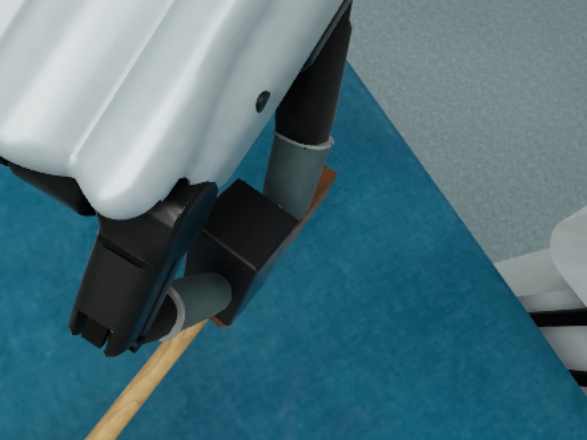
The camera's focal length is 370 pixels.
**Question:** Figure out whether the point at (439,41) or the point at (64,133) is nearer the camera.
a: the point at (64,133)
b: the point at (439,41)
**Answer:** a: the point at (64,133)

**Question:** does the point at (175,234) sit further than 2 in away from the lens
a: Yes
b: No
**Answer:** a: Yes

**Question:** How far is the point at (27,258) from where the picture was taken?
a: 11.3 in
b: 2.6 in
c: 23.6 in
d: 5.4 in
**Answer:** a: 11.3 in

**Question:** How much further from the lens than the point at (320,73) is the point at (450,156)?
a: 11.5 in
b: 43.4 in
c: 84.5 in
d: 22.3 in
**Answer:** b: 43.4 in

**Question:** Measure how far the point at (27,258) and the point at (175,234) are from each other.
a: 11.8 in
b: 2.7 in
c: 1.3 in
d: 5.7 in
**Answer:** a: 11.8 in

**Question:** Give me the range from the camera to the point at (403,23).
a: 110.5 in
b: 53.1 in
**Answer:** b: 53.1 in

